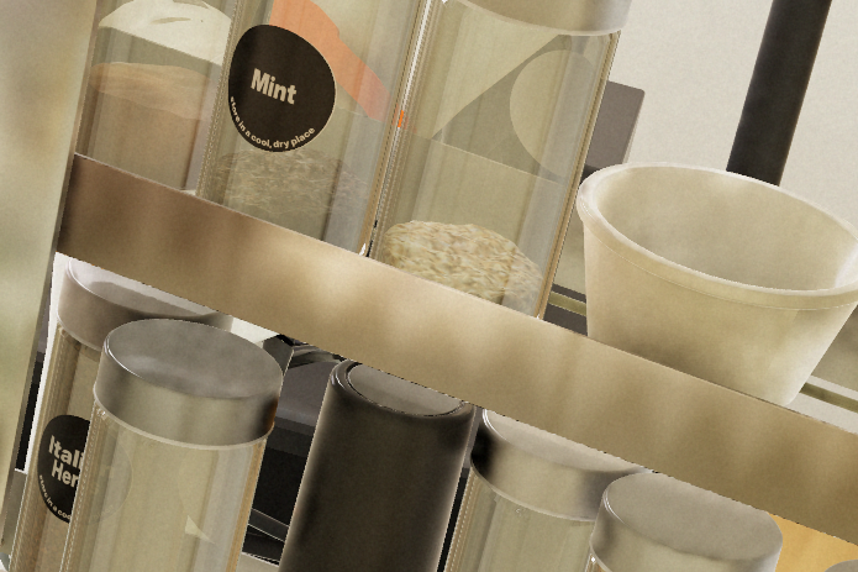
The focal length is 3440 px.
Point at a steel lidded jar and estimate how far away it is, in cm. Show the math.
Location: (180, 408)
Edges: (77, 484), (248, 525)
Size in pixels = √((248 − 77)² + (525 − 484)²) = 176 px
Real size ≈ 4.3 cm
Depth = focal length × real size ÷ size in pixels = 3440 × 4.3 ÷ 176 = 84.0 cm
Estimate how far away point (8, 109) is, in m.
0.79
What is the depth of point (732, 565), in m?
0.80
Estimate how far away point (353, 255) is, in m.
0.78
